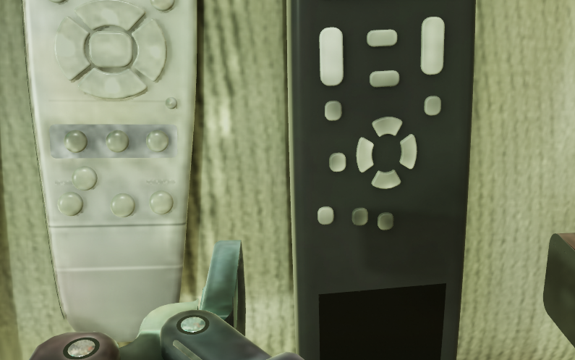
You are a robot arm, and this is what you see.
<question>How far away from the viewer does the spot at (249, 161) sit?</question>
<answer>About 21.4 cm.</answer>
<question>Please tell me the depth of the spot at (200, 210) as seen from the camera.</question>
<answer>Looks like 21.9 cm.</answer>
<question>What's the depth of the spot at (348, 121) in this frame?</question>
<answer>Close to 18.5 cm.</answer>
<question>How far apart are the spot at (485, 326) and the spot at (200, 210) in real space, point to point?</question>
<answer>Around 13.0 cm.</answer>
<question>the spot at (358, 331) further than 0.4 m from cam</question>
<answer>no</answer>
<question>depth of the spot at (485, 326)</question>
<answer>Roughly 26.3 cm.</answer>
